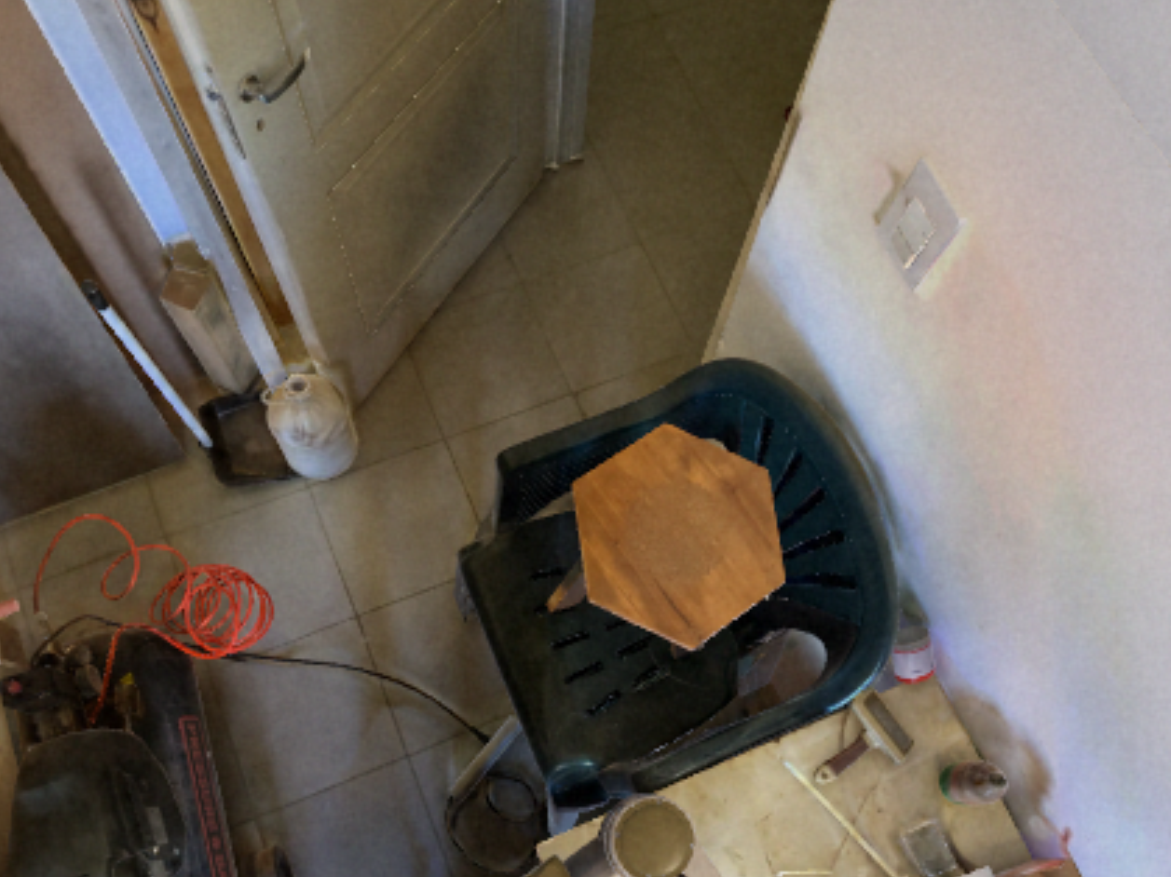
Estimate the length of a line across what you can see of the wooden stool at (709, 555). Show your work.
Actual size ≈ 27.2 cm
Endpoints: (573, 504), (784, 583)
Size in pixels = √((784 - 573)² + (583 - 504)²) = 225 px
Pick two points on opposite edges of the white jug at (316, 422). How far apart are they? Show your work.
Actual size ≈ 16.6 cm
Endpoints: (277, 443), (348, 407)
Size in pixels = √((348 - 277)² + (443 - 407)²) = 80 px
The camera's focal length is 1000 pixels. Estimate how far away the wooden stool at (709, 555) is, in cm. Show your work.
Depth = focal length × actual size / size in pixels = 1000 × 27.2 / 225 = 120.9 cm
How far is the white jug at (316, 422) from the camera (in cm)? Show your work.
Depth = focal length × actual size / size in pixels = 1000 × 16.6 / 80 = 207.5 cm
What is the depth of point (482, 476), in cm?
223.5
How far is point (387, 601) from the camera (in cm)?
213.3
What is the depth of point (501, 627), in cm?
155.4
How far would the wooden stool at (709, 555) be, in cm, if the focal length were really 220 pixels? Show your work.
Depth = focal length × actual size / size in pixels = 220 × 27.2 / 225 = 26.6 cm
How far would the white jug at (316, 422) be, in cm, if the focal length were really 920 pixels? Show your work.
Depth = focal length × actual size / size in pixels = 920 × 16.6 / 80 = 190.9 cm
